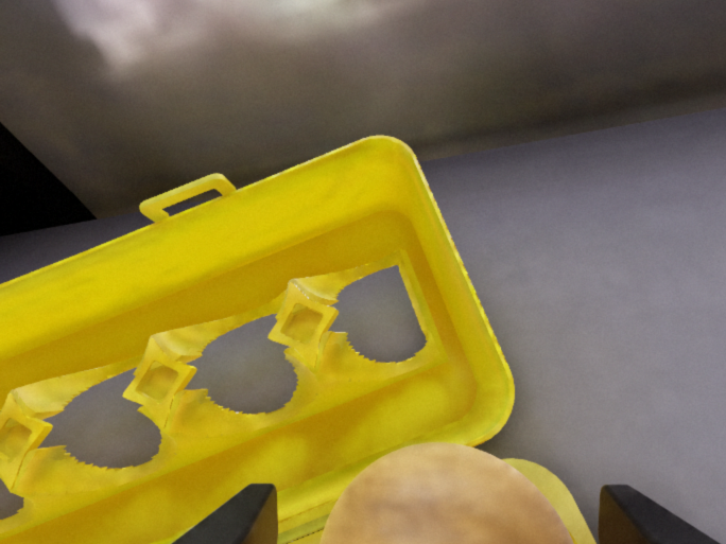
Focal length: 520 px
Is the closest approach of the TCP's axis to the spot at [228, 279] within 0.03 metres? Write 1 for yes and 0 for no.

0

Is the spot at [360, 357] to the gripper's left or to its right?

Looks like left.

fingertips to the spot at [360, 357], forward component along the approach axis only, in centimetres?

I'd say 6.9 centimetres.

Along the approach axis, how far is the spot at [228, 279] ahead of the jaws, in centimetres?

Still 10.2 centimetres.

